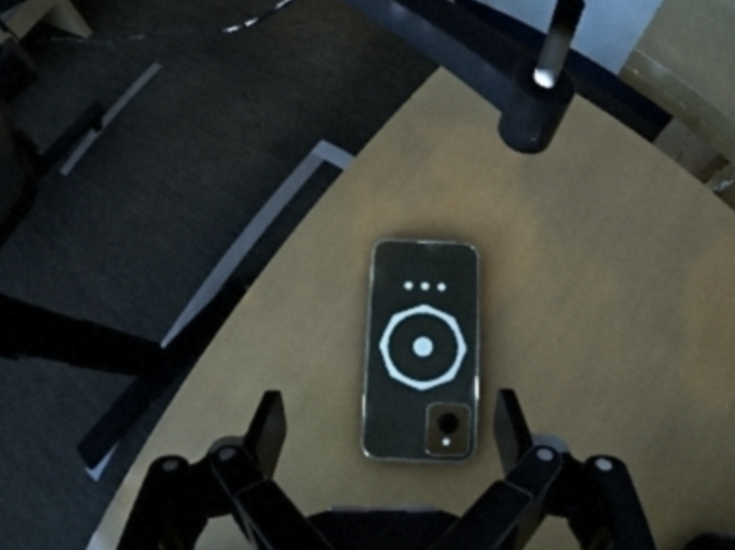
Compared with the jaws, is the grey phone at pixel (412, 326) on the left or the right?
Answer: Right.
I need the distance from the fingertips to the spot at pixel (300, 470). (in cm) A rough figure will do.
Answer: 13 centimetres.
If the end effector travels 20 centimetres straight along where it's pointed, does it stop short of the grey phone? True or false?
Answer: False.
